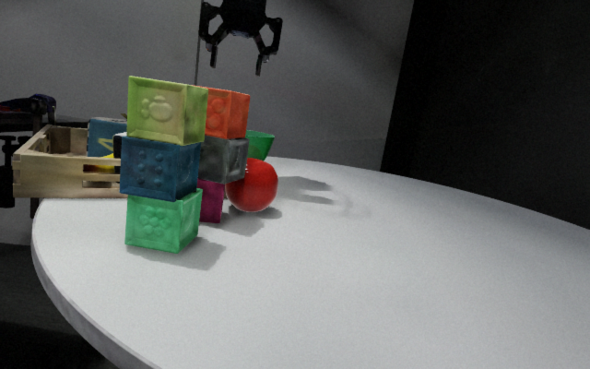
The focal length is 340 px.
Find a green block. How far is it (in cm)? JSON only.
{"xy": [174, 231], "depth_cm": 32.5}
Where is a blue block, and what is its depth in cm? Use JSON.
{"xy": [149, 171], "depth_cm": 31.3}
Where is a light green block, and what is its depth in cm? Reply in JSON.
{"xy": [152, 119], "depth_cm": 30.5}
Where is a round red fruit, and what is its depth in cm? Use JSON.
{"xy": [263, 184], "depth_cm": 46.1}
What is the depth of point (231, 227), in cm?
42.0
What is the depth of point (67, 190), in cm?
42.9
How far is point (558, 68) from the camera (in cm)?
93.3
